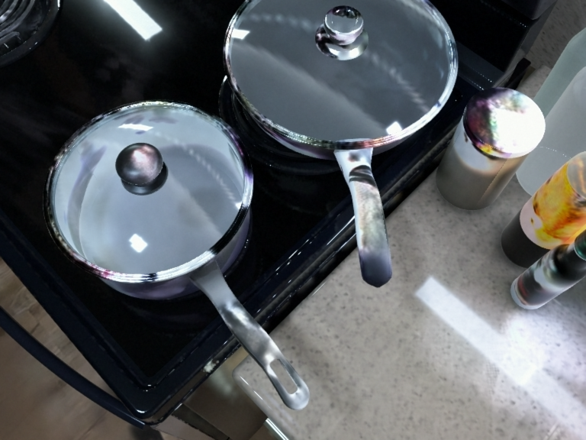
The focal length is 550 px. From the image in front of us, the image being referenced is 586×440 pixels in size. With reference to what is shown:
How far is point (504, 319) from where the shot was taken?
624 millimetres

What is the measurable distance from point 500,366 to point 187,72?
520 millimetres

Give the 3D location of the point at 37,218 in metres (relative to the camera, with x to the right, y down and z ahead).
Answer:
(-0.289, -0.002, 0.619)

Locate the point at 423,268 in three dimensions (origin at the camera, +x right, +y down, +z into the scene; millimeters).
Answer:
(155, 58, 650)

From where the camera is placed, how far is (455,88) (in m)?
0.693

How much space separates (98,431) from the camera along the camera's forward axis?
1381mm

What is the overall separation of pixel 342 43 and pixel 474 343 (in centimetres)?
36.2

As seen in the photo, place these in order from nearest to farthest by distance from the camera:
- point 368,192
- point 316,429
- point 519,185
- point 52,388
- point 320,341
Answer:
1. point 368,192
2. point 316,429
3. point 320,341
4. point 519,185
5. point 52,388

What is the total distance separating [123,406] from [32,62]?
45.4 cm

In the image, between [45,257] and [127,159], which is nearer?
[127,159]

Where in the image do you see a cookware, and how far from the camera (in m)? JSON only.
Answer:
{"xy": [111, 215], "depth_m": 0.492}

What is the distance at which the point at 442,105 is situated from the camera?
591 mm

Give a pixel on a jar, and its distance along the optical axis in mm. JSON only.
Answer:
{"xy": [504, 127], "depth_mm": 570}

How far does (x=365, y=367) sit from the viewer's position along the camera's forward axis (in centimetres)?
60.1

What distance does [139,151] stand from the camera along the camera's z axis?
48.4 cm

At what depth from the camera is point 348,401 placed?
1.921ft

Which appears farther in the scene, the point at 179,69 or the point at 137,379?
the point at 179,69

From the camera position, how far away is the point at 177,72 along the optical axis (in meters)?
0.711

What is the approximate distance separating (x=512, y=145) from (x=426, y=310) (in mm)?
205
